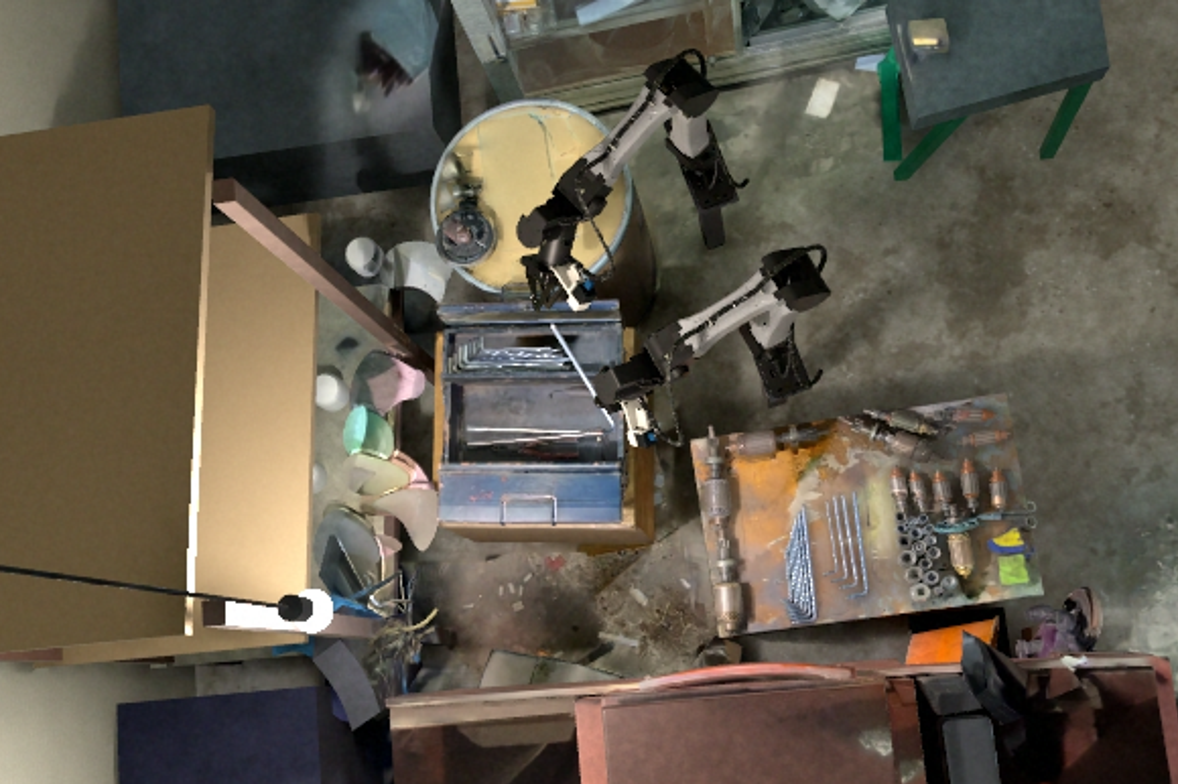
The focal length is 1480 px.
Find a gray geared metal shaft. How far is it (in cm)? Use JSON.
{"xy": [726, 614], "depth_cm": 284.9}
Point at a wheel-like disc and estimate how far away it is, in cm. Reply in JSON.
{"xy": [478, 232], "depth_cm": 291.2}
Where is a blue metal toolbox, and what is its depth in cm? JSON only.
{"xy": [476, 474], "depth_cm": 286.6}
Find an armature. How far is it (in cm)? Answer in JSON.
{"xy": [959, 535], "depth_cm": 280.2}
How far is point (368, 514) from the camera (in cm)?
304.8
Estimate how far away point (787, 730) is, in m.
2.498
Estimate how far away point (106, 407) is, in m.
2.108
